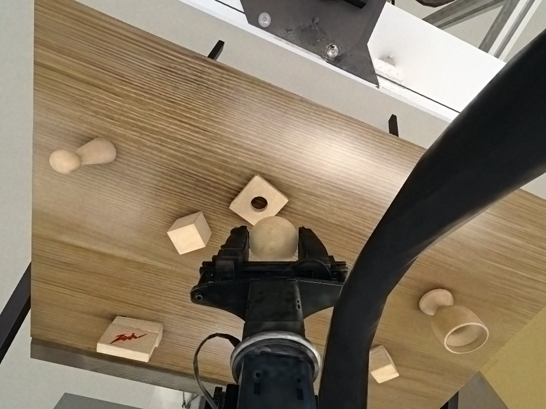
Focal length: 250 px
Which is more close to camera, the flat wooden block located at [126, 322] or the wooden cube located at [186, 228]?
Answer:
The wooden cube, it seems.
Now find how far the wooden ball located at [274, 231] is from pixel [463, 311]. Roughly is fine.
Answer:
Close to 0.25 meters.
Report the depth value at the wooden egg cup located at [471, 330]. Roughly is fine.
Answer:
About 0.29 meters from the camera.
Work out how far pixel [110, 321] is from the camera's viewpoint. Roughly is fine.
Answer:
0.34 meters.
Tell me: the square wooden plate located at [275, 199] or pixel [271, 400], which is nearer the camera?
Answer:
Closer: pixel [271, 400]
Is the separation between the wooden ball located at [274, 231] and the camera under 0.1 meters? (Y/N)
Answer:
N
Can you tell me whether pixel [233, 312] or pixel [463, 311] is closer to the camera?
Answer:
Pixel [233, 312] is in front.
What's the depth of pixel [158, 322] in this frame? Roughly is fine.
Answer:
That's 0.34 meters.
